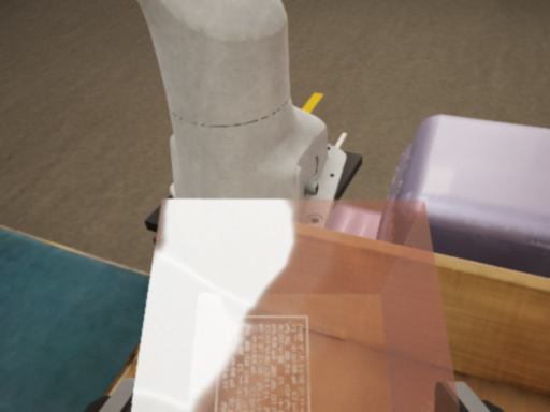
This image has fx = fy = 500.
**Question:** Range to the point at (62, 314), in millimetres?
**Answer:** 456

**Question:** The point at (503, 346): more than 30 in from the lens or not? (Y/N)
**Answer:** N

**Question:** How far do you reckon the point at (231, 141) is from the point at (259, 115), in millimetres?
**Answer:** 32

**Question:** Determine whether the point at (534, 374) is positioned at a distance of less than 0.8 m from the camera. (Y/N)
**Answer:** Y

